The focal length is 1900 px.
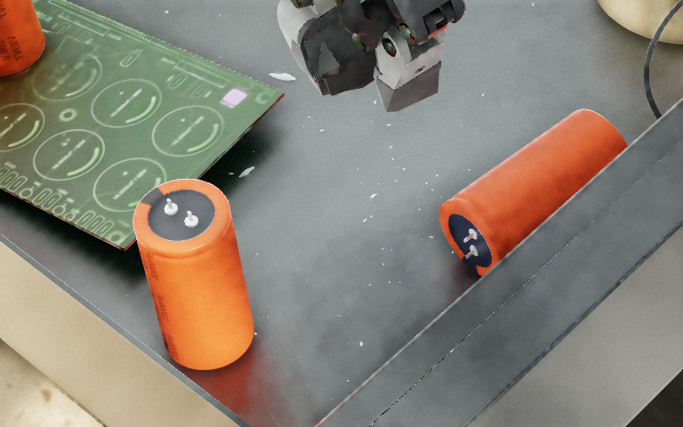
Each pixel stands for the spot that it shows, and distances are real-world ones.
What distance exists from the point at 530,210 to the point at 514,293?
100mm

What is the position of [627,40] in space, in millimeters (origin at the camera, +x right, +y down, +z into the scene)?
(123, -74, 818)

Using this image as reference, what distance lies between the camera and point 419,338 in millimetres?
617

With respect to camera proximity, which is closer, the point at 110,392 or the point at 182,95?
the point at 110,392

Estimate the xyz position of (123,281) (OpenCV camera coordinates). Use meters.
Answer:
(-0.087, 0.027, 0.755)

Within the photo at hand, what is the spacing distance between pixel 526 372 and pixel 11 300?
20.3 cm

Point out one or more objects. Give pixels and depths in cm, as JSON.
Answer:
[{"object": "orange capacitor", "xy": [187, 246], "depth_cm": 67.0}]

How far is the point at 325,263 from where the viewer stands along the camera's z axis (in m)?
0.752

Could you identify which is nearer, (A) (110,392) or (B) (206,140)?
(A) (110,392)

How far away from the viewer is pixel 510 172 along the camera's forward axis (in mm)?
728

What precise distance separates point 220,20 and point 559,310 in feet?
0.944

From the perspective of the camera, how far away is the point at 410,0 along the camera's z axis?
63.8 cm

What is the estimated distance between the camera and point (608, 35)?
821mm

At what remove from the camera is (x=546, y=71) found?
810mm

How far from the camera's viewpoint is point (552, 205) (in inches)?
28.55

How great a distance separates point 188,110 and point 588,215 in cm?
21.5

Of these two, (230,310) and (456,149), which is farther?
(456,149)

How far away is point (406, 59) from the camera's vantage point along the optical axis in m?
0.674
